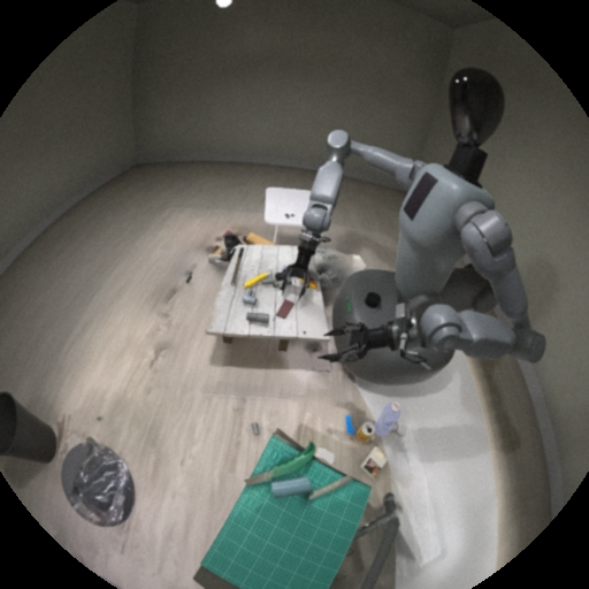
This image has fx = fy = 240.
What's the distance to the point at (296, 468) from the camera position? Answer: 476 millimetres
In the actual world, the translucent bottle seen at (383, 421) is how far from the green handled knife seen at (292, 463)? Answer: 371 millimetres
How far away from the viewer does the translucent bottle seen at (383, 421) sit? Answer: 690 millimetres
Find the distance between the point at (54, 285) and the white table seen at (273, 215). Answer: 1582 millimetres
Distance from the point at (448, 191) to the point at (296, 468)? Answer: 796 millimetres
Less than 870 millimetres between the lens and the green handled knife seen at (292, 463)? Answer: yes
If you stretched a string from the point at (400, 258) straight to the point at (269, 527), how long would it be? Answer: 879 millimetres
Is the point at (474, 381) at a shallower depth than the white table seen at (273, 215)? Answer: yes
